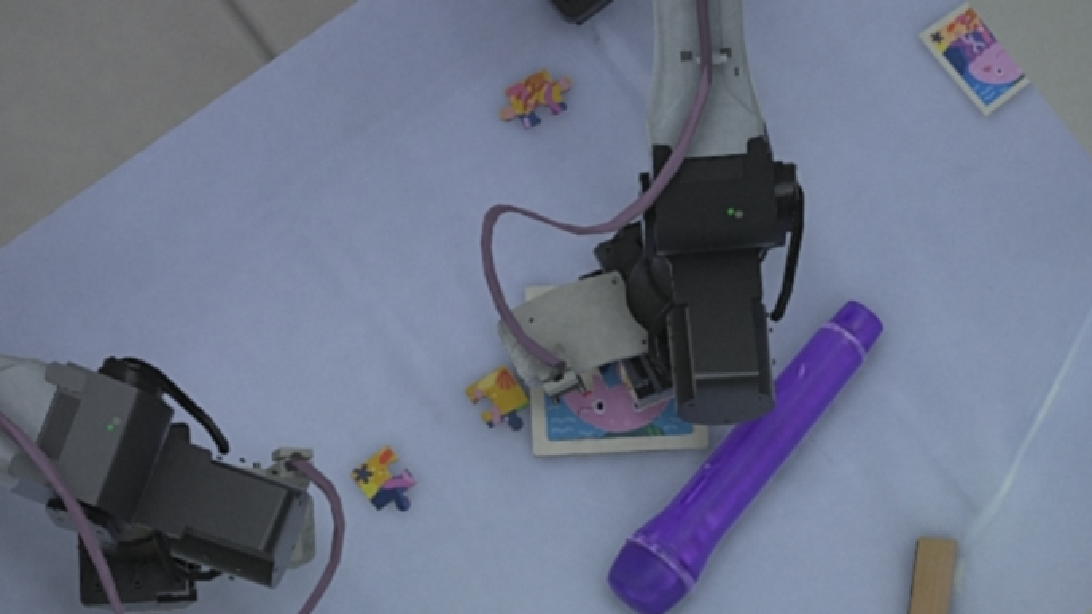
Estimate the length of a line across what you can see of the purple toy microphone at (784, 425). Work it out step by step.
Physical size: about 24.1 cm
Edge pixels: (624, 602), (881, 321)
Apparent size = sqrt((881 - 624)^2 + (602 - 321)^2) = 381 px
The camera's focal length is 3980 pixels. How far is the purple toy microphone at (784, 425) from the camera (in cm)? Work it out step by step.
Depth = focal length * physical size / apparent size = 3980 * 24.1 / 381 = 251.8 cm
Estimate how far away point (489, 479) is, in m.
2.467
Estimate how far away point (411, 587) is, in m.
2.452
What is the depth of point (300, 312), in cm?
249.2
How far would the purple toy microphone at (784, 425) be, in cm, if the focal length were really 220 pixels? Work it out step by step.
Depth = focal length * physical size / apparent size = 220 * 24.1 / 381 = 13.9 cm
